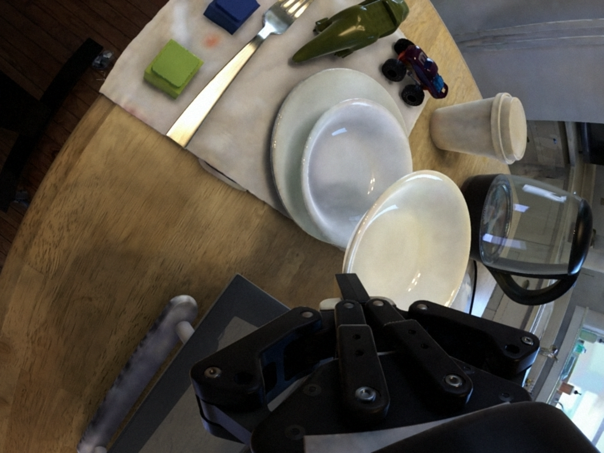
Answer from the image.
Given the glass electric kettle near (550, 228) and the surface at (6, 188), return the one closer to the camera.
The glass electric kettle near (550, 228).

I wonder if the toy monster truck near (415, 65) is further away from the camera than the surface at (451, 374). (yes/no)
Yes.

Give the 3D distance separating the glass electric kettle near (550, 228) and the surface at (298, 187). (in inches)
13.3 inches.

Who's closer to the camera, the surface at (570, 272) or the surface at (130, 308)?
The surface at (130, 308).

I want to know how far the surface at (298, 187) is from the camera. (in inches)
10.4 inches.

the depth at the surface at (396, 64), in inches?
11.1 inches.

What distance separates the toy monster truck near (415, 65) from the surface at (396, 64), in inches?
0.9 inches.

